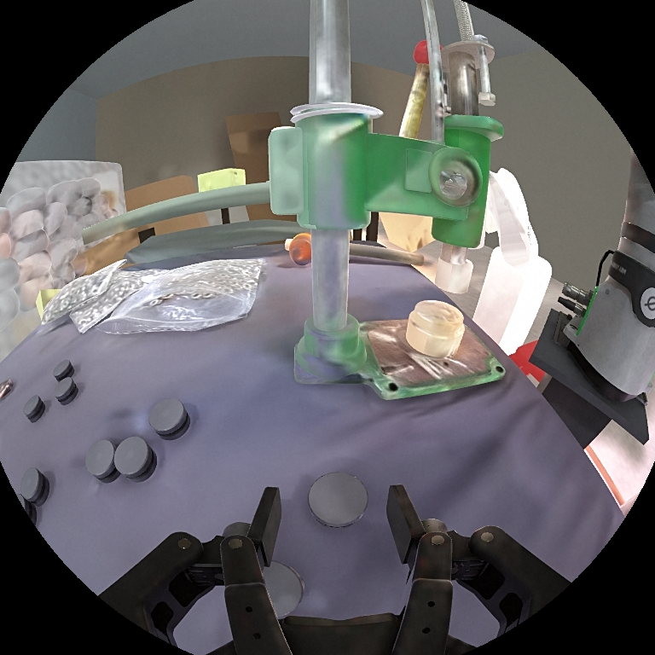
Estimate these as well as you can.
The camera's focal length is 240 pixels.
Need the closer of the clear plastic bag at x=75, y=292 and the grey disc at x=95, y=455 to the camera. the grey disc
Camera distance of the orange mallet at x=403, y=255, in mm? 487 mm
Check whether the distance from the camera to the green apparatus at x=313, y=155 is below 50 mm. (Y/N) N
